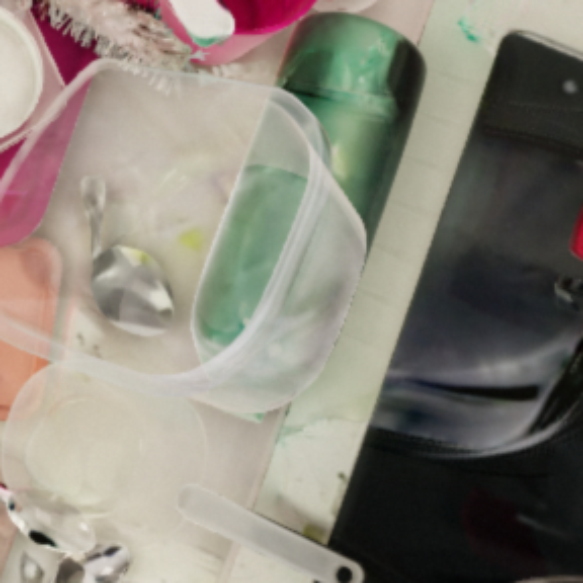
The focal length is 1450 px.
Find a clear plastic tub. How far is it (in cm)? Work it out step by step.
Position in the image: (187, 136)
Opposite edges: (6, 172), (355, 288)
Apparent size = sqrt((355 - 6)**2 + (288 - 172)**2) = 368 px
Physical size ~ 18.5 cm
Distance = focal length * physical size / apparent size = 1450 * 18.5 / 368 = 72.9 cm
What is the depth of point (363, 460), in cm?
74.2
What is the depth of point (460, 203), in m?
0.768
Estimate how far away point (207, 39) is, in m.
0.662
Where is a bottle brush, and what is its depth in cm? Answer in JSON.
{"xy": [92, 17], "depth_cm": 74.9}
